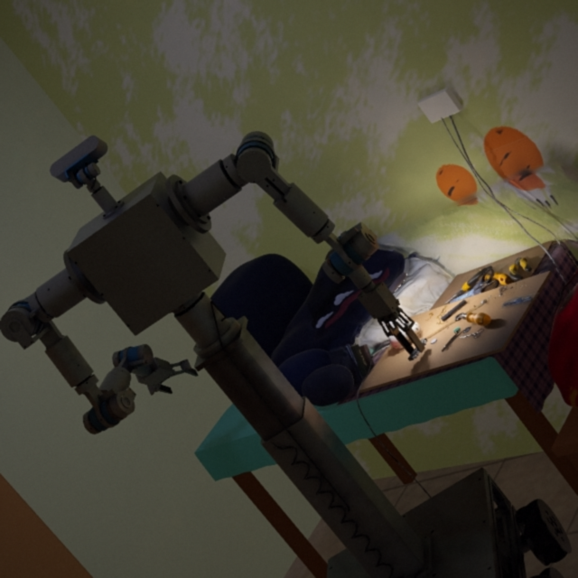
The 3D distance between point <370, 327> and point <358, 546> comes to 0.74 m.
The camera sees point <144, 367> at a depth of 4.40 m.
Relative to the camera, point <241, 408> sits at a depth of 3.94 m.
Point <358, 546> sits 4.06 m from the camera.
